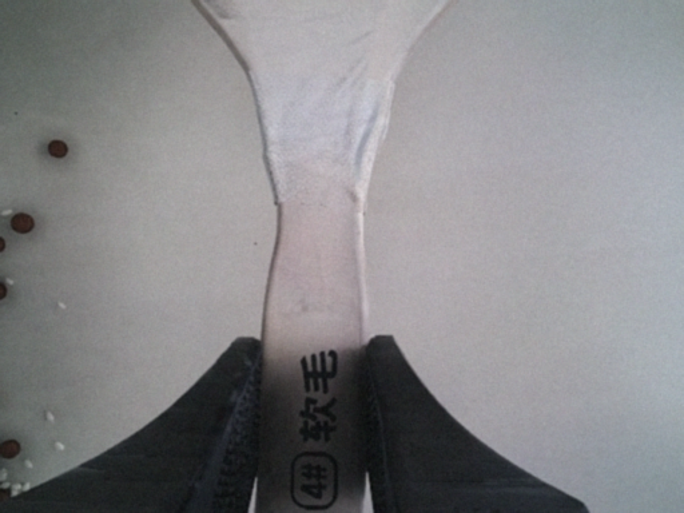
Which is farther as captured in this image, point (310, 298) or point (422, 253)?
point (422, 253)

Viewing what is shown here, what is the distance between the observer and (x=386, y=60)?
127 millimetres

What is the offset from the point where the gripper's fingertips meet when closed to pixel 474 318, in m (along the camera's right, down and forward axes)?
(0.058, -0.002, 0.098)

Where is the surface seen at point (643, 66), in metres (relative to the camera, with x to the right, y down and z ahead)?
(0.119, -0.075, 0.234)

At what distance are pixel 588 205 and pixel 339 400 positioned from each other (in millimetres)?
154

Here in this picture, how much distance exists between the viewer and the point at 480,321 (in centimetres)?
23.4

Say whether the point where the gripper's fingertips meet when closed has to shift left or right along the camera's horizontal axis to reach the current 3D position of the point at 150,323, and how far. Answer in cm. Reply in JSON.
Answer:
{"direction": "left", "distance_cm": 6.8}

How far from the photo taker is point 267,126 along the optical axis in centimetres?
12.6

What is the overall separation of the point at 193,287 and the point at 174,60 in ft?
0.289

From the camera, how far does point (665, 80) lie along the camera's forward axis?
235 millimetres

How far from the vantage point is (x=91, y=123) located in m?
0.229

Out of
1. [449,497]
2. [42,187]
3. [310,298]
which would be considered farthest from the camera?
[42,187]

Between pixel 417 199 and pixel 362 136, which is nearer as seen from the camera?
pixel 362 136

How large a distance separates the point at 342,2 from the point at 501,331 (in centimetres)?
14.9

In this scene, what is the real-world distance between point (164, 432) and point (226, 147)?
0.156 meters

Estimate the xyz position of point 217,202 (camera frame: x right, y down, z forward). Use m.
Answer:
(-0.048, -0.021, 0.231)

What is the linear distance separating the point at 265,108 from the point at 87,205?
0.434 feet

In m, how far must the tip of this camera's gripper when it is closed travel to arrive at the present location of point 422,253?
0.108

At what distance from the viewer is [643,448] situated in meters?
0.235

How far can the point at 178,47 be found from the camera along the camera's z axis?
0.755 ft

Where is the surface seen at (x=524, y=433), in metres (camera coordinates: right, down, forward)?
(0.072, 0.070, 0.234)

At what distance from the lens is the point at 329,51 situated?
127mm

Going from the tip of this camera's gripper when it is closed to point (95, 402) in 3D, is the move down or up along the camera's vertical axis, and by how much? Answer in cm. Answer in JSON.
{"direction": "down", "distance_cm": 3.1}

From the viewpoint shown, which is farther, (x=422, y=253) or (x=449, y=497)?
(x=422, y=253)

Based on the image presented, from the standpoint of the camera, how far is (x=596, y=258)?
0.769 ft

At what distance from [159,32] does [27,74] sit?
5.3 cm

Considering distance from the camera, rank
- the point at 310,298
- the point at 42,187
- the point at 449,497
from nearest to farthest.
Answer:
the point at 449,497 → the point at 310,298 → the point at 42,187
